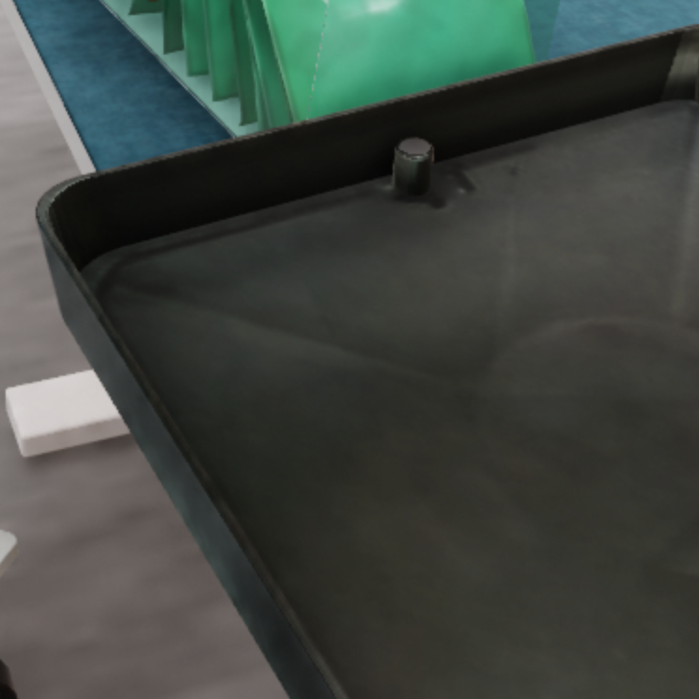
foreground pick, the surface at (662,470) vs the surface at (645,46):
the surface at (662,470)
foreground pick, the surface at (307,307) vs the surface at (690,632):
the surface at (690,632)
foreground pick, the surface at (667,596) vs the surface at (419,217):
the surface at (667,596)
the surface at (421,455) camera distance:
417 mm
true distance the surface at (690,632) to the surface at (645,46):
238 mm
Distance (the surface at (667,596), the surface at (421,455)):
74 mm
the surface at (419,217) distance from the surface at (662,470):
122 mm
